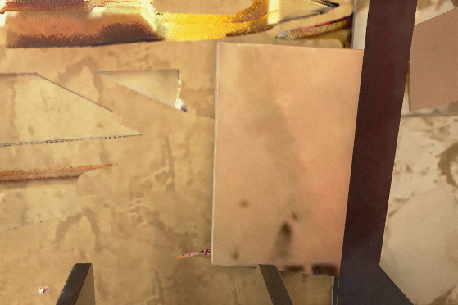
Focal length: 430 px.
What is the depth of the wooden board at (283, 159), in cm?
27.1
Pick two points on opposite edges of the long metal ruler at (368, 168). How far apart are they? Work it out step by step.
Real size ≈ 2.7 cm
Endpoints: (351, 166), (392, 172)
Apparent size = √((392 - 351)² + (172 - 166)²) = 41 px
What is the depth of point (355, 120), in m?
0.263
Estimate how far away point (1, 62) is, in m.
0.261
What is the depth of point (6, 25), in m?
0.254
